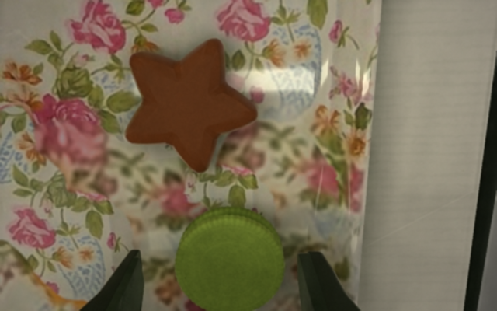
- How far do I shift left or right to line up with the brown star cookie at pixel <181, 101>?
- 0.015 meters left
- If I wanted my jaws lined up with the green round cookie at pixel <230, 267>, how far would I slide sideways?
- 0.002 meters right
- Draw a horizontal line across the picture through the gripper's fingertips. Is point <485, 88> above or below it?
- above
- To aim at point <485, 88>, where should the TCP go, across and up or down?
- 0.102 meters right; 0.071 meters up
